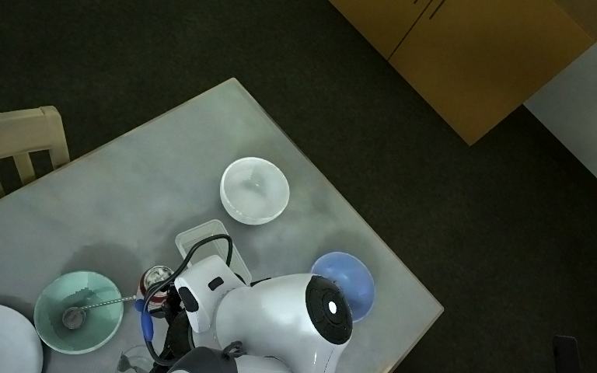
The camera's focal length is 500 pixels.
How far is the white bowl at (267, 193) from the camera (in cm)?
109.6
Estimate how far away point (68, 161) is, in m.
1.041
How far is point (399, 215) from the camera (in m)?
2.200
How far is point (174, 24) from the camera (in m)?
2.258
